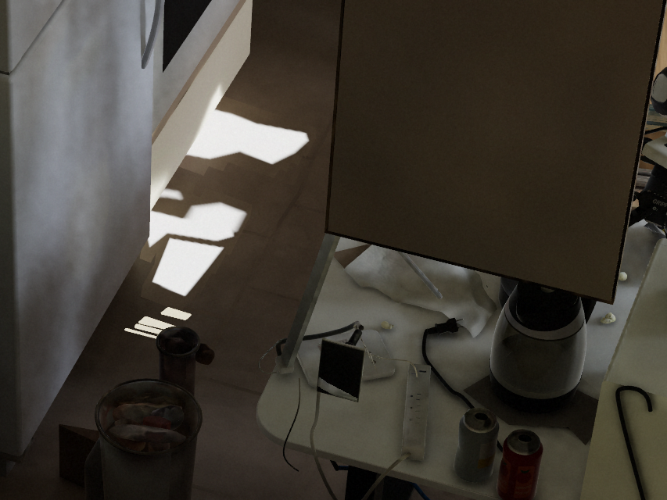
the spot at x=578, y=67 depth (from camera): 351 centimeters
the spot at x=499, y=402 depth (from camera): 428 centimeters
the kettle located at x=555, y=349 depth (from camera): 417 centimeters
the spot at x=205, y=498 depth (from camera): 510 centimeters
the dark cylindrical container located at x=177, y=355 depth (from camera): 472 centimeters
the large bin located at x=130, y=411 depth (from camera): 466 centimeters
